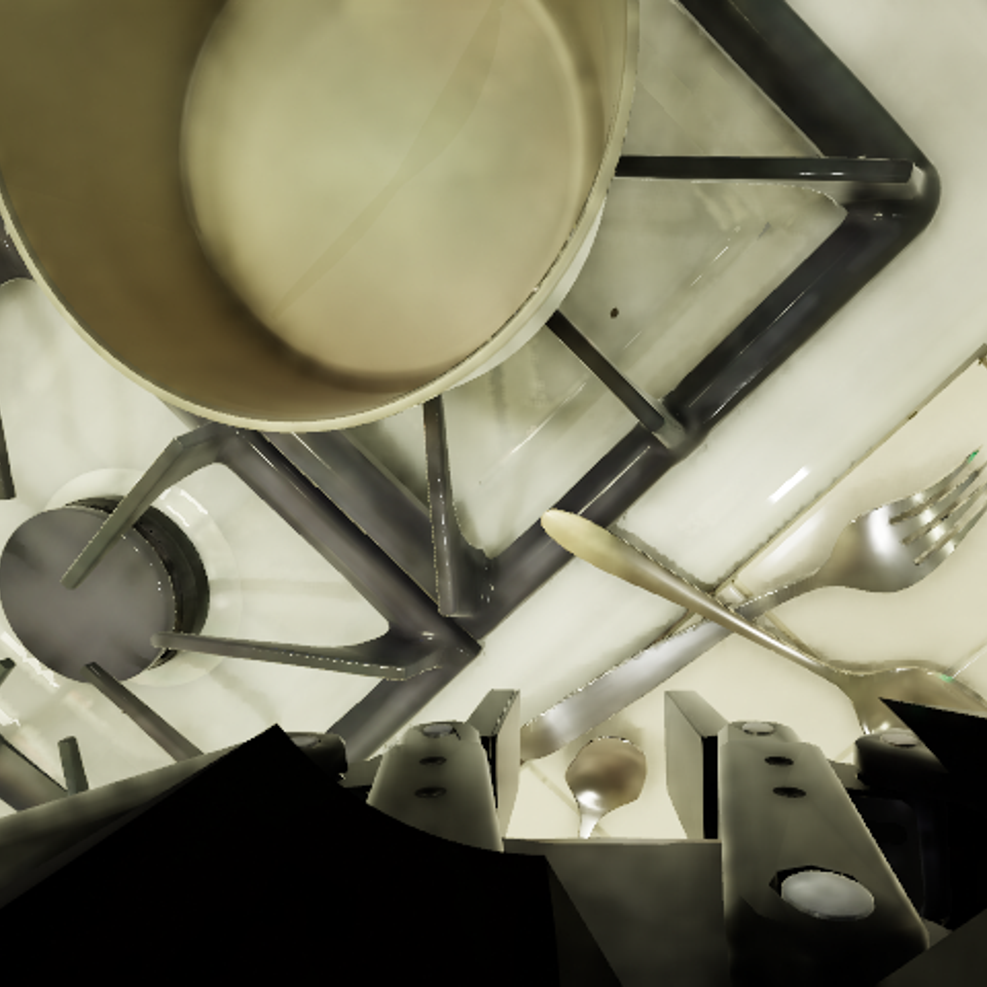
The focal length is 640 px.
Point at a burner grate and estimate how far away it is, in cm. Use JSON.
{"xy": [418, 646], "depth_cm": 24.8}
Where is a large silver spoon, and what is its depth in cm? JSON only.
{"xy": [656, 576], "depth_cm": 23.1}
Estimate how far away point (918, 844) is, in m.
0.081
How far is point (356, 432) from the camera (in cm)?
27.7
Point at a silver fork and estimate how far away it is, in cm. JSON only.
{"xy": [879, 547], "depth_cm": 21.0}
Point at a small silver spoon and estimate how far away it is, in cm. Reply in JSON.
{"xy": [603, 790], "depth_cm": 25.4}
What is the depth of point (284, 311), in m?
0.210
